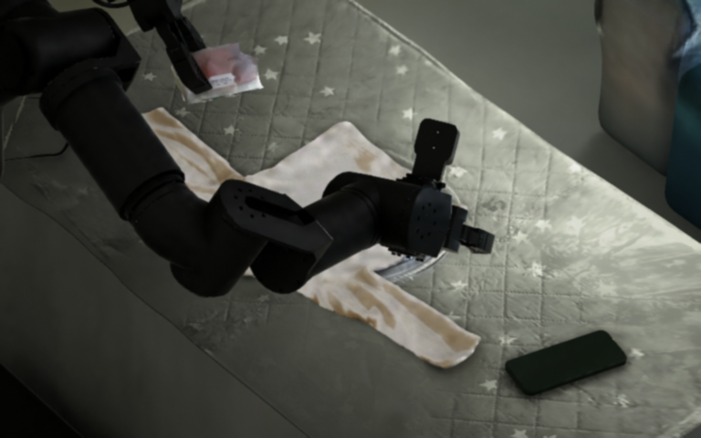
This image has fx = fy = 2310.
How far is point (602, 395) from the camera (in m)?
3.040
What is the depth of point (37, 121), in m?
3.456
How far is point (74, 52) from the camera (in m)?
2.579
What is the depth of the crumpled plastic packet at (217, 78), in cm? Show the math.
True size ≈ 7.6 cm
Edge pixels: (211, 46), (221, 97)
Size in the image = √((221 - 211)² + (97 - 46)²) = 52 px
Distance from the camera = focal length · true size / size in the image = 2310 · 7.6 / 52 = 337.6 cm
